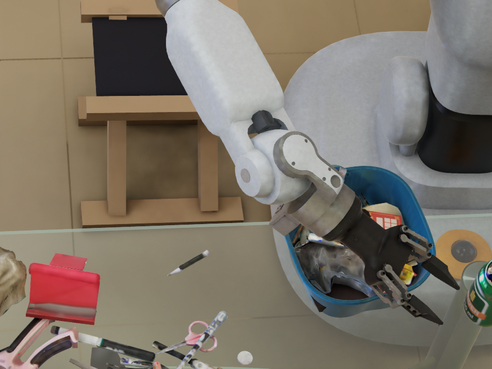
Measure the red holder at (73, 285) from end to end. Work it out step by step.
Physical span: about 9.7 cm
Opposite edges: (30, 283), (98, 292)
Apparent span = sqrt((98 - 30)^2 + (292 - 283)^2) = 69 px
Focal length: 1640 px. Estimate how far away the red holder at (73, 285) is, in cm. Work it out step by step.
Depth = focal length * physical span / apparent span = 1640 * 9.7 / 69 = 230.6 cm
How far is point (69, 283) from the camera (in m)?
2.321
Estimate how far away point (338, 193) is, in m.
2.078
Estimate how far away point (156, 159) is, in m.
3.010
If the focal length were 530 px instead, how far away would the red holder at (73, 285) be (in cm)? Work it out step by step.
Depth = focal length * physical span / apparent span = 530 * 9.7 / 69 = 74.5 cm
